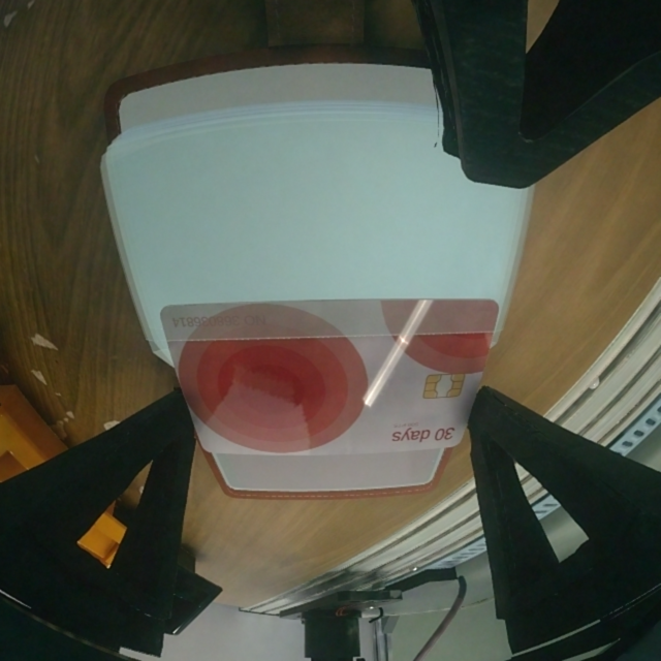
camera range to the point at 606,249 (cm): 8
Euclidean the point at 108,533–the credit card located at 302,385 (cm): 15
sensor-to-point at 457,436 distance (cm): 10
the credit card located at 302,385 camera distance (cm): 9
